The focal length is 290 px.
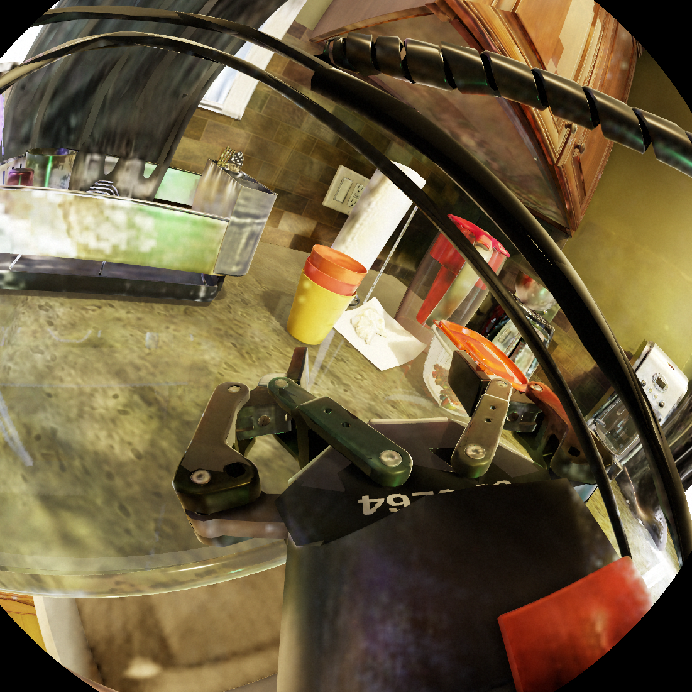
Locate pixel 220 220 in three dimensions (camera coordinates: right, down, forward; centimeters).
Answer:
(-13.1, -13.1, 27.0)

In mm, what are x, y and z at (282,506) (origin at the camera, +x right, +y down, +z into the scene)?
(-15, 41, 66)

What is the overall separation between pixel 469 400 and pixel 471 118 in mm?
699

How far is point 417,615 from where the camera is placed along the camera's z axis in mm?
25

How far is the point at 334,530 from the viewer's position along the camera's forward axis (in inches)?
2.26

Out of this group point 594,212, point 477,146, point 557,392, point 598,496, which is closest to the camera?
point 557,392

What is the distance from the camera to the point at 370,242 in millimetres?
501

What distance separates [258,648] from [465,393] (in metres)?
0.348

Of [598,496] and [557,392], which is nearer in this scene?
[557,392]

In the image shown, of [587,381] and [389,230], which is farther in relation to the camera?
[587,381]

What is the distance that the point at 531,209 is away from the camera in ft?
2.914

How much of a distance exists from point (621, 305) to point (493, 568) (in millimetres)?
1136

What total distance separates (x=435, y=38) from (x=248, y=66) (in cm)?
48.9

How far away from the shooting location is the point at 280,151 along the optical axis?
532 millimetres

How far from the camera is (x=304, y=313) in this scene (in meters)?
0.363

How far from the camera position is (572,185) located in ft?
1.717

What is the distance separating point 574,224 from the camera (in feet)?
2.295
